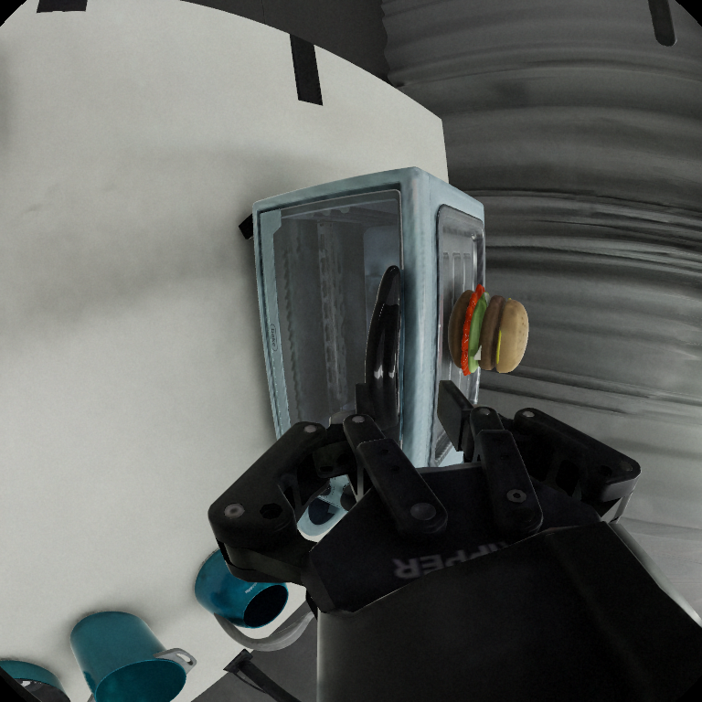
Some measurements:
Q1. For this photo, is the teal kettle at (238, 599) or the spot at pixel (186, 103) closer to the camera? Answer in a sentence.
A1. Comparing how far the teal kettle at (238, 599) and the spot at pixel (186, 103) are from the camera, the nearer is the spot at pixel (186, 103).

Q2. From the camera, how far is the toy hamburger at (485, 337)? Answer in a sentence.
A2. The toy hamburger at (485, 337) lies at roughly 250 mm from the camera.

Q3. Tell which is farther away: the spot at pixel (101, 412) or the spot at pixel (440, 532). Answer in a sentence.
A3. Seen from the camera, of the spot at pixel (101, 412) and the spot at pixel (440, 532) the further one is the spot at pixel (101, 412).

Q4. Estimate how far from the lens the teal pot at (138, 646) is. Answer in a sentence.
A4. The camera sees the teal pot at (138, 646) at a depth of 177 mm.

